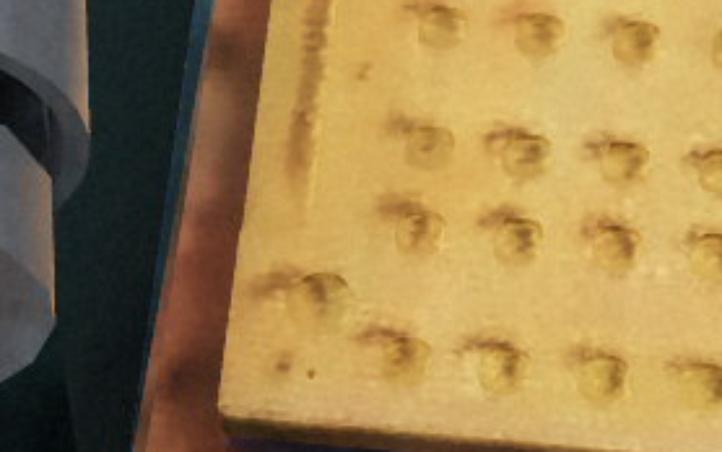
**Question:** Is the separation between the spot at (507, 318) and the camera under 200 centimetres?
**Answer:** Yes

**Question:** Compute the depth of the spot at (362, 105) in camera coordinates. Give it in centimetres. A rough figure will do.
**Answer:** 116

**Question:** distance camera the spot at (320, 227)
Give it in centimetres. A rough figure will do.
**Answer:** 113

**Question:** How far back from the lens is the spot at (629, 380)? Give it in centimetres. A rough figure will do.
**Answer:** 110

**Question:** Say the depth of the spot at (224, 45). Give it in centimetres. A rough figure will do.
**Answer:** 123

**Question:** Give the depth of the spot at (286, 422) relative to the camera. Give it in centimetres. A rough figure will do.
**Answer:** 110

